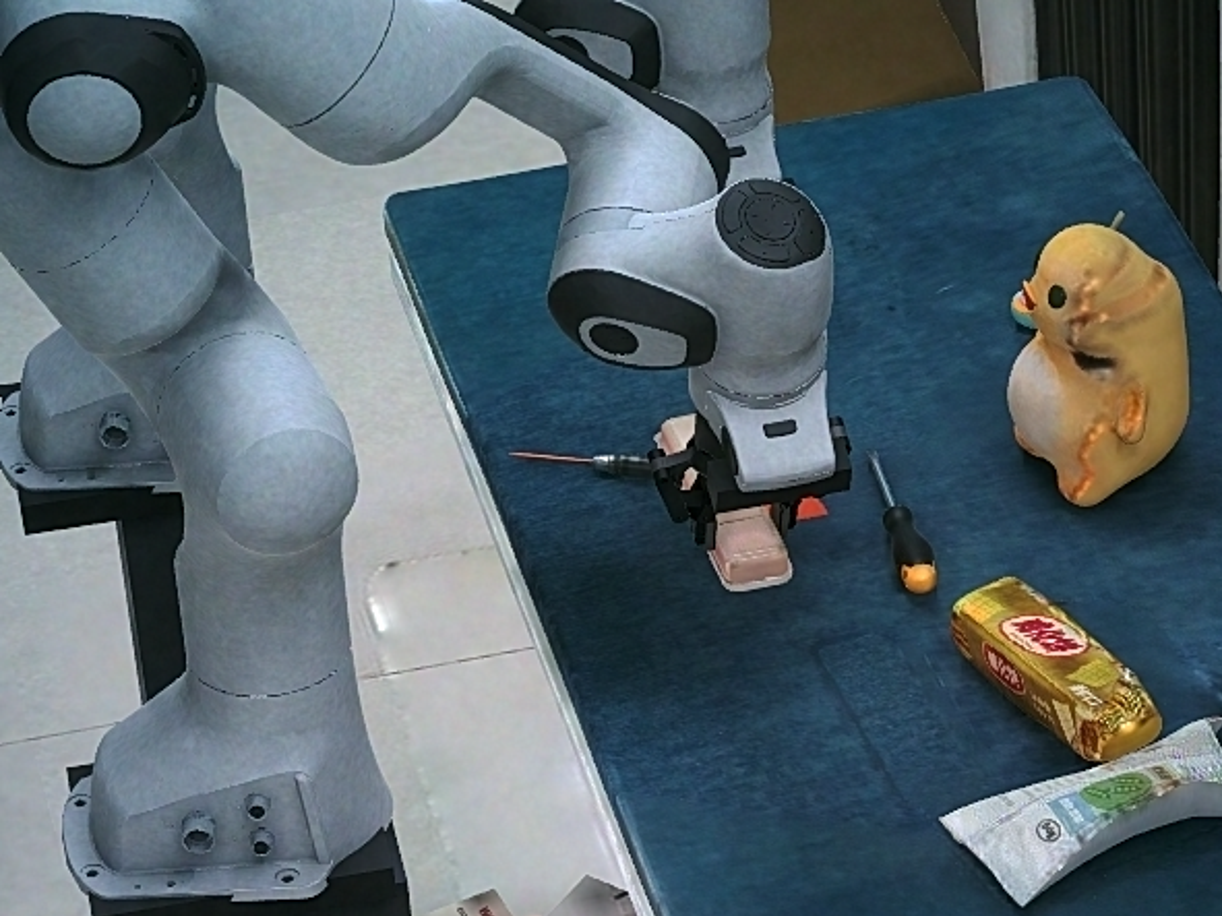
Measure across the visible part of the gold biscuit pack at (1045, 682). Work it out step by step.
Actual size: about 7.0 cm
Opposite edges: (1021, 710), (1087, 634)
Size in pixels = sqrt((1087 - 1021)^2 + (710 - 634)^2) = 101 px
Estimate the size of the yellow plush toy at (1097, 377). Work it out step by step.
Actual size: about 20.7 cm
Opposite edges: (1097, 225), (1097, 504)
Size in pixels = 504 - 225 = 279 px
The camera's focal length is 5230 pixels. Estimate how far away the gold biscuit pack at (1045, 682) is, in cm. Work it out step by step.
Depth = focal length * actual size / size in pixels = 5230 * 7.0 / 101 = 362.5 cm
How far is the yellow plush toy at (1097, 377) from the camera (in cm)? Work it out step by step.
Depth = focal length * actual size / size in pixels = 5230 * 20.7 / 279 = 388.0 cm
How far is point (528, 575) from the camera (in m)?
3.831
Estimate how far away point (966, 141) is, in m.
4.297
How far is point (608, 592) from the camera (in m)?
3.798
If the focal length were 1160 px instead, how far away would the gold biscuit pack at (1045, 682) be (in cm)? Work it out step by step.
Depth = focal length * actual size / size in pixels = 1160 * 7.0 / 101 = 80.4 cm
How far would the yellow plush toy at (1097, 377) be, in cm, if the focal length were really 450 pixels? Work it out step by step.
Depth = focal length * actual size / size in pixels = 450 * 20.7 / 279 = 33.4 cm
